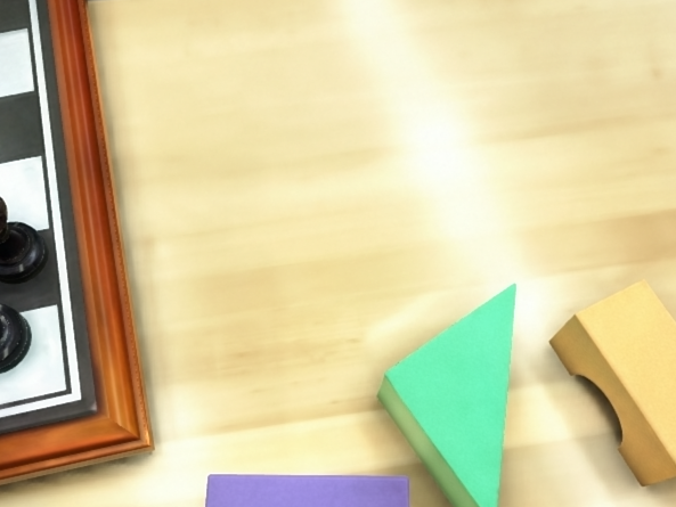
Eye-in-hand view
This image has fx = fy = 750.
From the spot at (553, 123), how far is the arch block at (599, 340)? In cm, please. No need to be exact. Tell me briefly.
Roughly 14 cm.
how far away is the spot at (53, 109) from the camera in this shot
In cm, please. No need to be exact. Answer in a sentence.
The depth is 37 cm.
I need to know which of the green triangle block at (451, 413) and the spot at (536, 349) is farther from the camera. Answer in a sentence.
It's the spot at (536, 349).
